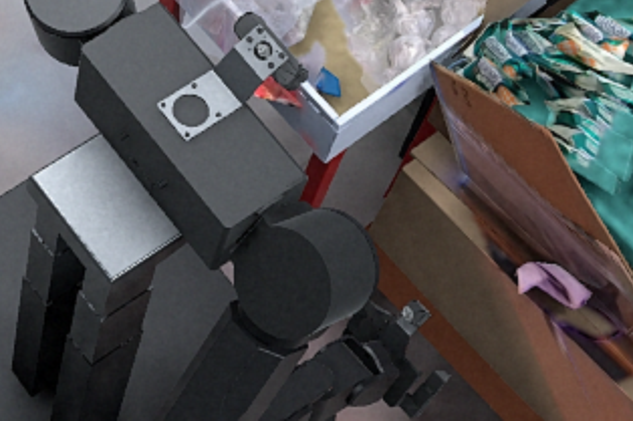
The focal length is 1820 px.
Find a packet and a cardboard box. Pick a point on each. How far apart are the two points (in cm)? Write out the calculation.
Packet: pixel (591, 35), depth ≈ 227.5 cm
Cardboard box: pixel (498, 146), depth ≈ 225.7 cm
Offset across the image ≈ 18.3 cm
Depth offset = 227.5 - 225.7 = 1.8 cm
Distance = √(offset across the image² + depth offset²) = √(18.3² + 1.8²) = 18.4 cm
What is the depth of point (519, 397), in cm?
249.0
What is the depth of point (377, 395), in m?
2.283
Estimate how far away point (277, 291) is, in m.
1.896
